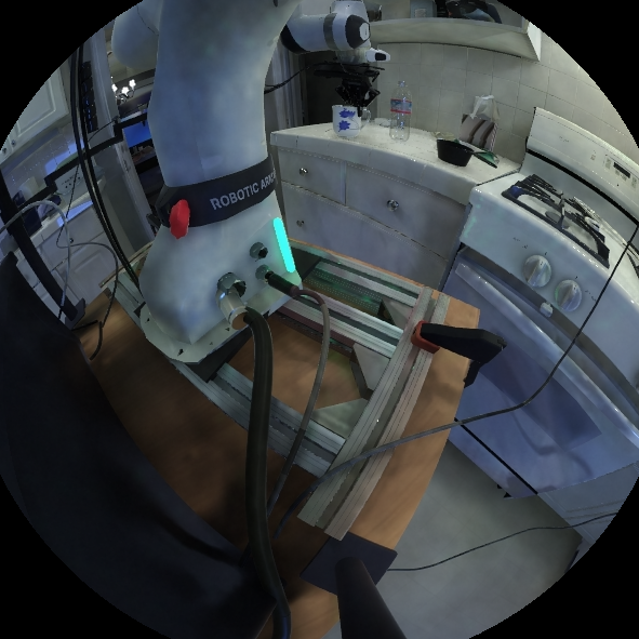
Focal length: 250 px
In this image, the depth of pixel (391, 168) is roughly 484 millimetres.
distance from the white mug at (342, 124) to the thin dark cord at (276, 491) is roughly 792 millimetres
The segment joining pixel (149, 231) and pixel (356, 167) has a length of 1599 millimetres.
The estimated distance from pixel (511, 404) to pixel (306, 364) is 569 millimetres.
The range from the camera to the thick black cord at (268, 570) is 104 millimetres.
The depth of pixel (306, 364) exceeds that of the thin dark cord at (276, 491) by 120 millimetres.
